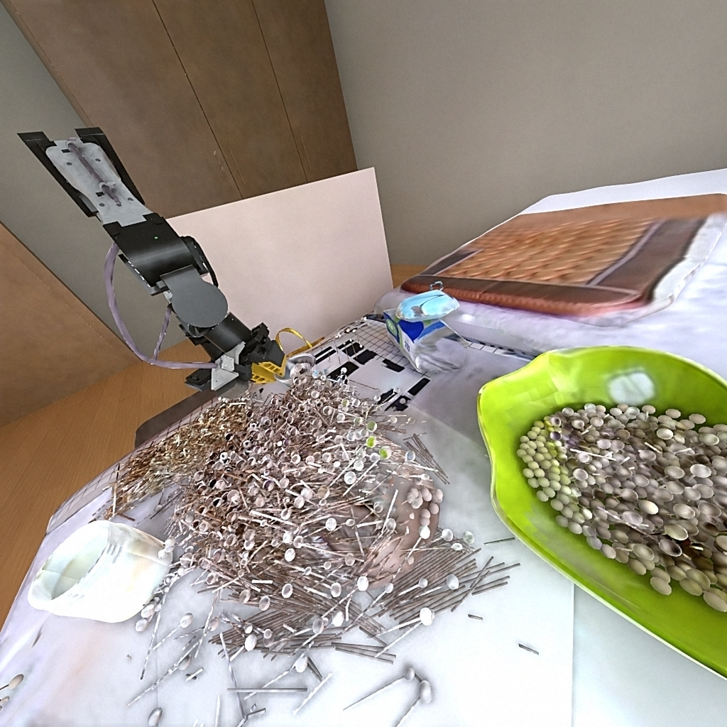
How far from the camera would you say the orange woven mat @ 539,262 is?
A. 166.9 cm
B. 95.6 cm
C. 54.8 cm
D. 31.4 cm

C

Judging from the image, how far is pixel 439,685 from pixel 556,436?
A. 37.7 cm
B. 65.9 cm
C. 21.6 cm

C

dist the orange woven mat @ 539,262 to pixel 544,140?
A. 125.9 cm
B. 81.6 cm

A

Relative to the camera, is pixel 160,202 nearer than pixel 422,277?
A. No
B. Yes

A

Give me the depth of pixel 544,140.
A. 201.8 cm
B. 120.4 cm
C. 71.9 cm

B

